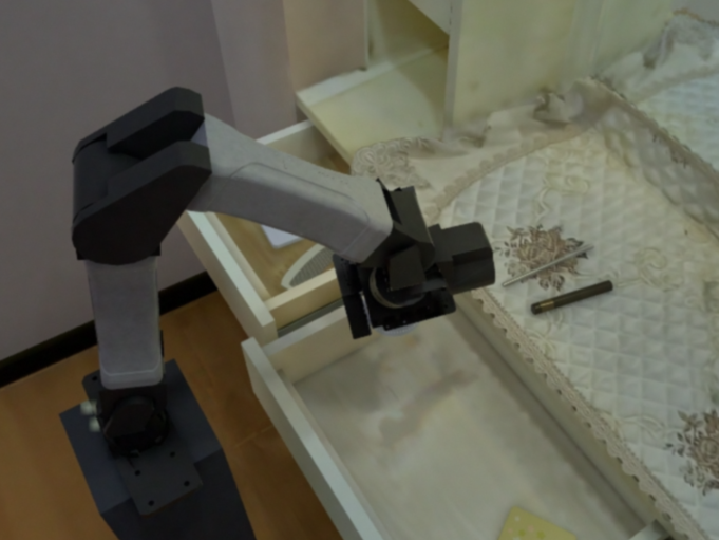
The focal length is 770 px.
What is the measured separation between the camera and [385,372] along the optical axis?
110.1 cm

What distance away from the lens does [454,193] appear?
112.3cm

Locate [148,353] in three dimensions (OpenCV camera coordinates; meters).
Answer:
(-0.200, 0.079, 0.754)

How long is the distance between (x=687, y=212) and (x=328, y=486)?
2.070 ft

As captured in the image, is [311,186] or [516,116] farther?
[516,116]

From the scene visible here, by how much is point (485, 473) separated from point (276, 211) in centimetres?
53.0

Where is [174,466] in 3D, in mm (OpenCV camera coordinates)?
(-202, 216, 874)

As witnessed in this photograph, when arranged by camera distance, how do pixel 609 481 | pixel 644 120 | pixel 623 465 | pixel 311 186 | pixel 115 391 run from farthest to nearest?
pixel 644 120 → pixel 609 481 → pixel 623 465 → pixel 115 391 → pixel 311 186

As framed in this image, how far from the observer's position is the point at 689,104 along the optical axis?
3.299 ft

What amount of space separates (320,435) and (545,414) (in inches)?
12.27

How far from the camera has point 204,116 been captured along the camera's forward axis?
0.605 m

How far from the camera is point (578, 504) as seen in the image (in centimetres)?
97.0

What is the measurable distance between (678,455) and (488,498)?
0.812ft

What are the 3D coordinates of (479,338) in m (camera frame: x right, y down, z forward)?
(0.178, 0.102, 1.131)

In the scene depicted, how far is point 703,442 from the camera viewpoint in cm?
86.5

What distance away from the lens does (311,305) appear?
3.634ft

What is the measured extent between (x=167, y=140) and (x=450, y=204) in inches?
22.44

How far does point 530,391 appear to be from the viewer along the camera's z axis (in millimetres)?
1073

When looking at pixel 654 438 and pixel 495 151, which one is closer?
pixel 654 438

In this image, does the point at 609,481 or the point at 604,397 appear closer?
the point at 604,397

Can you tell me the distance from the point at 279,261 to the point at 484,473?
0.456 meters

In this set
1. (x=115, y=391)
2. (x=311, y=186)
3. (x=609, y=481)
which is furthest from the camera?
(x=609, y=481)

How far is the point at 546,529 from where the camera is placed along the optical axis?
945mm
